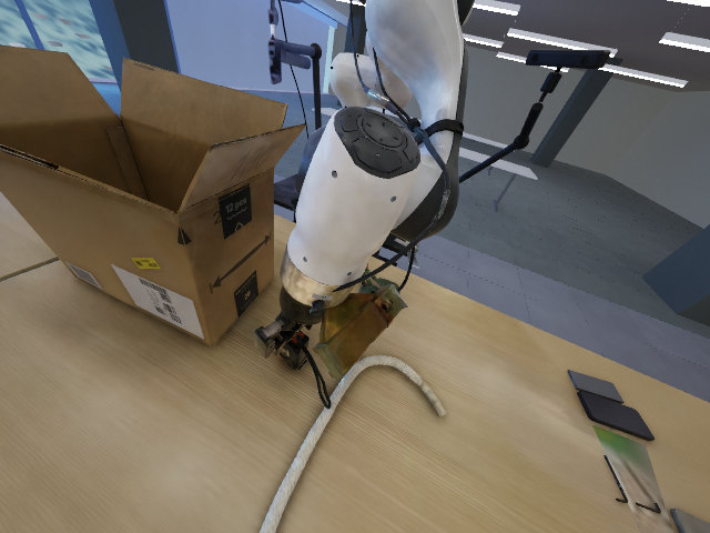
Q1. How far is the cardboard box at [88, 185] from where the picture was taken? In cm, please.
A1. about 27.2 centimeters

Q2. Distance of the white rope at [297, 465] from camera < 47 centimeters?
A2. yep

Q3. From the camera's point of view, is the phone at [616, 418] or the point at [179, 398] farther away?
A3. the phone at [616, 418]

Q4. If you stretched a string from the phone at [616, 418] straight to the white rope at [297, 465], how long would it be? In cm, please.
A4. about 59.7 centimeters

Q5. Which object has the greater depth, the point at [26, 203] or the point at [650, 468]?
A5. the point at [650, 468]

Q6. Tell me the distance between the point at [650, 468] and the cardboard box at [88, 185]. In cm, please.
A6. about 93.6 centimeters

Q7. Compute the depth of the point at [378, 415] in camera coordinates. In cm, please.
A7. about 38.8 centimeters

